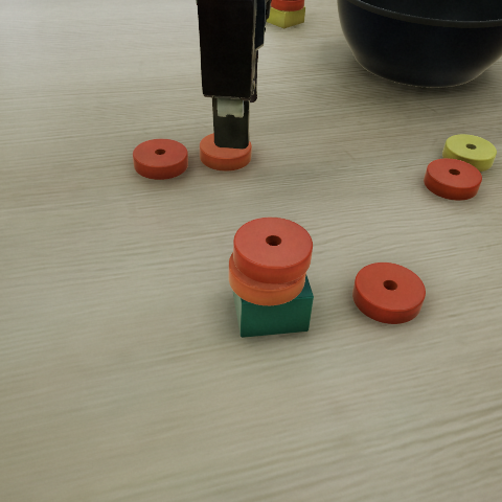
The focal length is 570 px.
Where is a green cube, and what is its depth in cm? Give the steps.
Pixel: (293, 312)
Endpoints: (236, 315), (312, 301)
Size in pixels = sqrt((312 - 236)**2 + (315 - 301)**2) = 77 px
Physical size ~ 3.8 cm
Depth = focal length * physical size / size in pixels = 570 * 3.8 / 77 = 28.1 cm
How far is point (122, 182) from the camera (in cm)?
36.9
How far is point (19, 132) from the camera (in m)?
0.411
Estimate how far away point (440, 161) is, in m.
0.387
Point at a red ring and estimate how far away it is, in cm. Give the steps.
Pixel: (438, 174)
Endpoints: (425, 172), (480, 186)
Size in pixels = sqrt((480 - 425)**2 + (186 - 172)**2) = 57 px
Physical size ~ 3.5 cm
Depth = focal length * physical size / size in pixels = 570 * 3.5 / 57 = 35.0 cm
